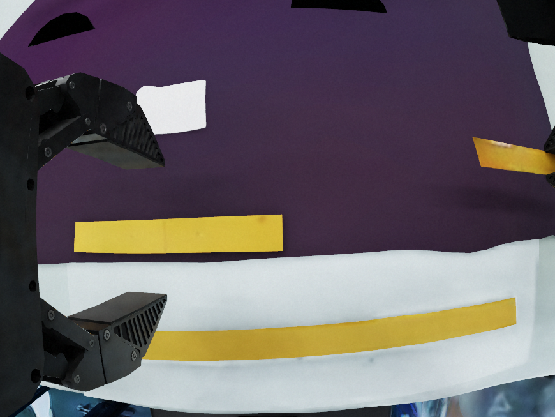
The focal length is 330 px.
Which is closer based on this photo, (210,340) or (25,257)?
(25,257)

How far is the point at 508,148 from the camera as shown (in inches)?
6.65

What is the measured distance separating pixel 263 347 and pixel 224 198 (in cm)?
11.1

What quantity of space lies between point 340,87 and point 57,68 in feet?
0.841

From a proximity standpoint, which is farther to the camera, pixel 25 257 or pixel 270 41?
pixel 270 41

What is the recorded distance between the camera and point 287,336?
0.228 m

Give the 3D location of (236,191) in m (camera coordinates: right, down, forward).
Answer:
(-0.029, -0.012, 0.234)

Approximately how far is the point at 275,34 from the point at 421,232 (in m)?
0.188

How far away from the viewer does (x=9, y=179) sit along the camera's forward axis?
2.26 inches

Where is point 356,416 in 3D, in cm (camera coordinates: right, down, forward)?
(17.8, 46.9, 64.0)

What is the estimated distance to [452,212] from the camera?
0.751 ft

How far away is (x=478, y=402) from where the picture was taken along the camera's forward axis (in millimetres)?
508

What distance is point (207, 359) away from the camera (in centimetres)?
22.8

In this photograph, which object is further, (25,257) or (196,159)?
(196,159)

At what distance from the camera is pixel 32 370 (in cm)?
5.8

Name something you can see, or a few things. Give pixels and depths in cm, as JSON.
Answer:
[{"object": "long yellow strip", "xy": [314, 341], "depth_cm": 22.7}, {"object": "short orange-yellow strip", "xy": [536, 158], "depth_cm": 16.8}]

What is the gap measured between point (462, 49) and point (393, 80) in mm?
79

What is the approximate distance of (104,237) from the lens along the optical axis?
23.4 cm
